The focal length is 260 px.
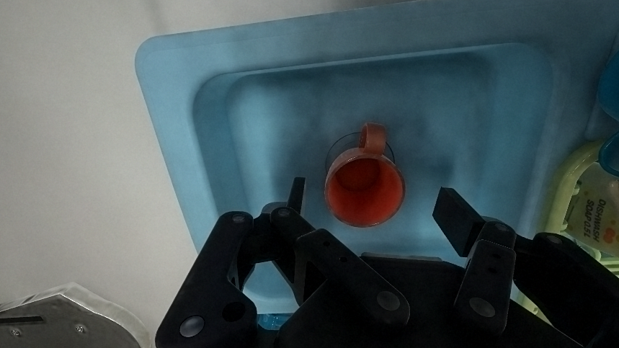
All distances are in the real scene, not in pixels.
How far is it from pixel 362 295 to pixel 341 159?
0.120 m

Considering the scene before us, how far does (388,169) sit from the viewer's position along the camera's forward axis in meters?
0.202

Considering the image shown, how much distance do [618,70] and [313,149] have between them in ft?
0.564

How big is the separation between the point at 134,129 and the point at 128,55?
0.220 feet

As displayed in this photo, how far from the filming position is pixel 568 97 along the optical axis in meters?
0.131

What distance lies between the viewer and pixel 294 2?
0.689 ft

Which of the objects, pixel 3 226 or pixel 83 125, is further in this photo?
pixel 3 226

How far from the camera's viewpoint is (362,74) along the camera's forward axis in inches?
7.49

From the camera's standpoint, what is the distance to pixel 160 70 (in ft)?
0.463

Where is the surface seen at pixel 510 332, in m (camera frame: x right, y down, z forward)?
(0.054, 0.043, 0.067)

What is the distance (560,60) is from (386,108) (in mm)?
98

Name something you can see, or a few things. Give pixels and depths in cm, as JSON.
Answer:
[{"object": "red cup", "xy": [366, 181], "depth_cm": 22.5}, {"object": "grey metal mounting plate", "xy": [65, 336], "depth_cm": 36.0}]

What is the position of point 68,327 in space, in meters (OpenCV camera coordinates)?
(-0.324, 0.209, 0.353)

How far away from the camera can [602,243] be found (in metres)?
0.170

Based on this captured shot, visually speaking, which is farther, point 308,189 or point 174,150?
point 308,189

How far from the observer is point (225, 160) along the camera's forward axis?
0.192m

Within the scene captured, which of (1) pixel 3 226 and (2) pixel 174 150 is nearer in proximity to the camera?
(2) pixel 174 150

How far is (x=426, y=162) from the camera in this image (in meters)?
0.214
